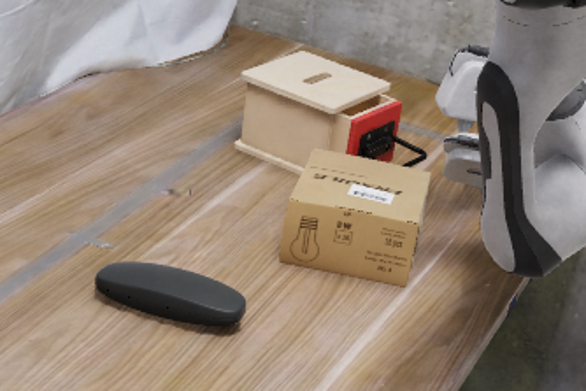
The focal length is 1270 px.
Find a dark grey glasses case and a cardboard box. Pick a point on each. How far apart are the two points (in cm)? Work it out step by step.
Dark grey glasses case: at (206, 305), depth ≈ 130.0 cm
Cardboard box: at (381, 221), depth ≈ 143.9 cm
Difference in the image plane ≈ 19.6 cm
Depth difference = 143.9 - 130.0 = 13.9 cm
Straight-line distance = sqrt(difference in the image plane^2 + depth difference^2) = sqrt(19.6^2 + 13.9^2) = 24.0 cm
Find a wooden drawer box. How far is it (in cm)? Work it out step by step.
Pixel: (302, 99)
Edges: (244, 116), (401, 106)
Apparent span = sqrt((401 - 244)^2 + (116 - 106)^2) = 157 px
True span ≈ 21.3 cm
Distance from the camera = focal length * true span / apparent span = 1270 * 21.3 / 157 = 172.3 cm
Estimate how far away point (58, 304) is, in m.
1.313
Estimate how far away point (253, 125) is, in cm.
170.6
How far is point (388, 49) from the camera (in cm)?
212.1
